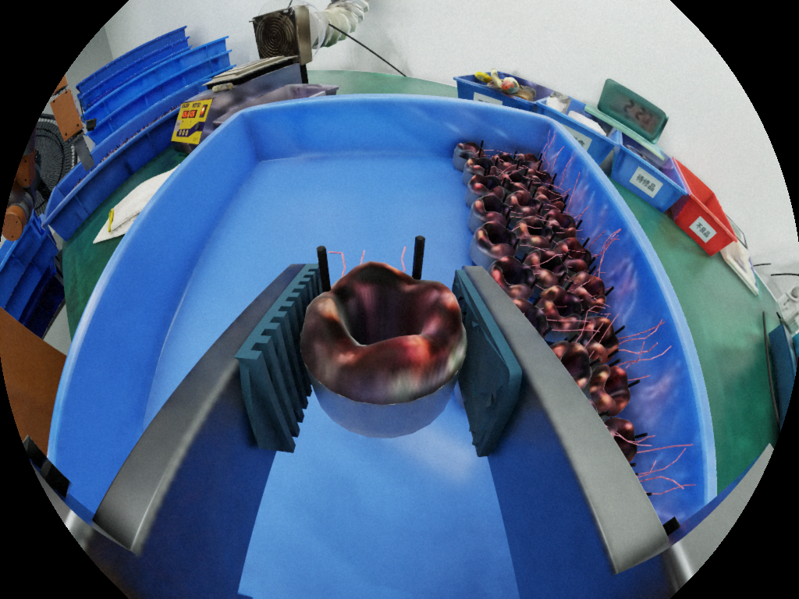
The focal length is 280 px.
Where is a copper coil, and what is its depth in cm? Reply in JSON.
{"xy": [397, 328], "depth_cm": 6.8}
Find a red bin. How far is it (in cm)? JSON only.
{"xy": [694, 214], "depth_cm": 24.8}
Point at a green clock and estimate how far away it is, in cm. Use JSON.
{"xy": [629, 116], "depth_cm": 31.0}
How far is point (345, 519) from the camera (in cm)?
11.6
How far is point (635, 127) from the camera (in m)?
0.315
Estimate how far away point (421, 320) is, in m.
0.058
